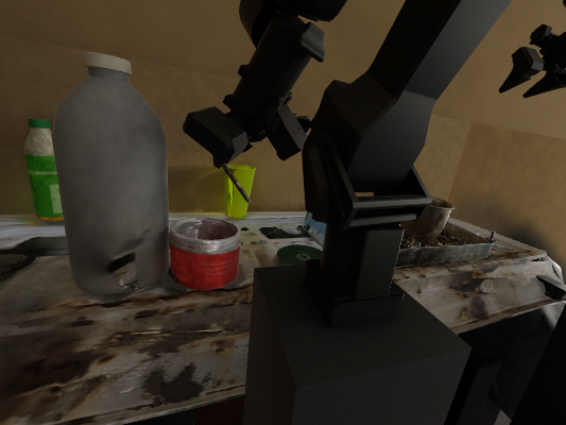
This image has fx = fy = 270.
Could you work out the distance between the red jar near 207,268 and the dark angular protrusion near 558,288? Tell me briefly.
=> Estimated: 81.3 centimetres.
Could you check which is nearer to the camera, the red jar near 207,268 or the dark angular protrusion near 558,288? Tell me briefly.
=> The red jar is closer to the camera.
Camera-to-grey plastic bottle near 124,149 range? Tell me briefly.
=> Looks like 32.4 centimetres.
